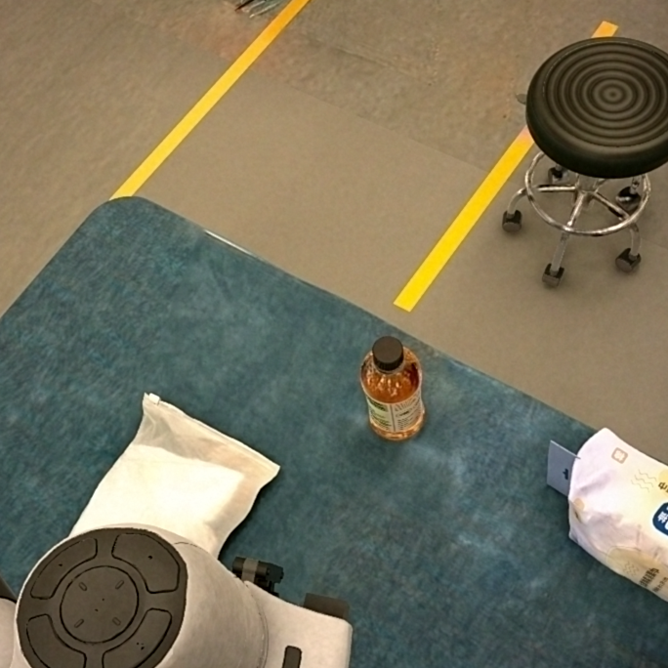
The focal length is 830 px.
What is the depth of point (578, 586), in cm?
89.4
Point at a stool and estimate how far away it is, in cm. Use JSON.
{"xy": [614, 104], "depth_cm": 152.1}
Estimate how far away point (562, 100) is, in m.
1.533
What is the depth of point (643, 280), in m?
1.864
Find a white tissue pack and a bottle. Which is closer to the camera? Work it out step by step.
White tissue pack: pixel (613, 505), depth ~ 81.5 cm
Bottle: pixel (390, 420), depth ~ 91.2 cm
Comparison: 81.5 < 91.2
Closer: white tissue pack
